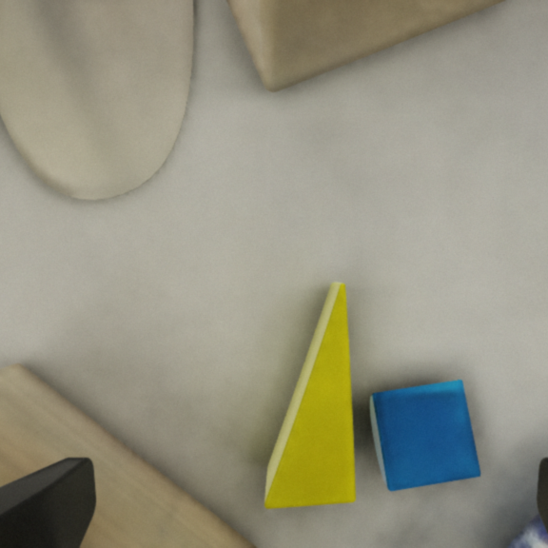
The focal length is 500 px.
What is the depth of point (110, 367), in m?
0.160
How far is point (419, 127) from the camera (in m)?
0.167
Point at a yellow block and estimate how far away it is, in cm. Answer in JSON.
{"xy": [301, 468], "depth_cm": 13.4}
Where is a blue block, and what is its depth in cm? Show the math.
Pixel: (426, 439)
Endpoints: (415, 386), (431, 484)
Size in the image = sqrt((431 - 415)^2 + (484 - 386)^2) = 99 px
Real size ≈ 2.9 cm
Depth = focal length * real size / size in the image = 500 * 2.9 / 99 = 14.6 cm
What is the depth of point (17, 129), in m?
0.152
